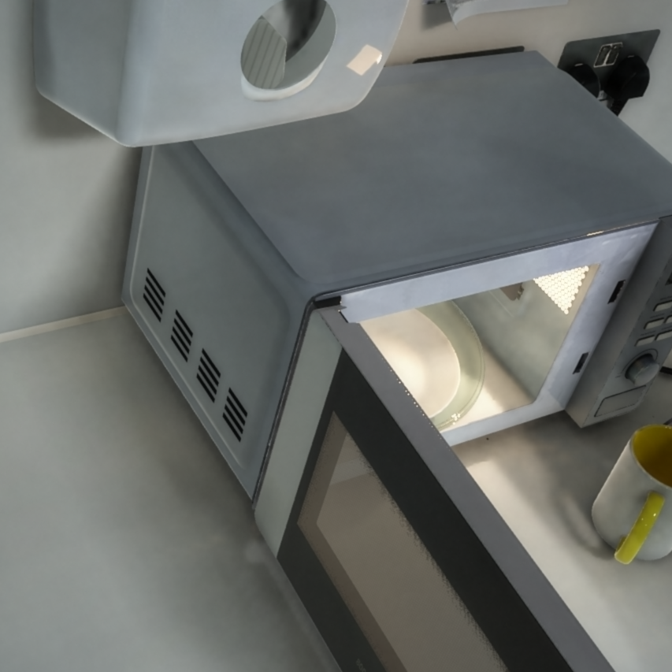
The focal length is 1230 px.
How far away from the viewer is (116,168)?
107.9cm

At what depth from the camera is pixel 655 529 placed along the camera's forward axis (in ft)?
3.558

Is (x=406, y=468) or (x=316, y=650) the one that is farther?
(x=316, y=650)

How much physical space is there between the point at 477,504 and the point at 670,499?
1.178ft

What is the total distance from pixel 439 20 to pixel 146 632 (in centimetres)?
62.9

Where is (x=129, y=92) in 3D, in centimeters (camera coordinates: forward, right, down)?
(87.2, -14.6, -17.2)

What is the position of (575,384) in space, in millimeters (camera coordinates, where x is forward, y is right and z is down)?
(1196, 233, 47)

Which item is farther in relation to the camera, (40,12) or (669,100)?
(669,100)

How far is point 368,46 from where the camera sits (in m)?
0.957

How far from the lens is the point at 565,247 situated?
40.01 inches

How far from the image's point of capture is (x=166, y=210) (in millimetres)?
1045

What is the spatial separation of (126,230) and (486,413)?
0.376m

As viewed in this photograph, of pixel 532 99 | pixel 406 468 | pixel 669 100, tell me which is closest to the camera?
pixel 406 468

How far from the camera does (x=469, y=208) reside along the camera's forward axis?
1.008 m

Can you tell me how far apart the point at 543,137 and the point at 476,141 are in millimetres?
74

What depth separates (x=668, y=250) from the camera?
1066mm

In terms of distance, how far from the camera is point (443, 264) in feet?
3.103
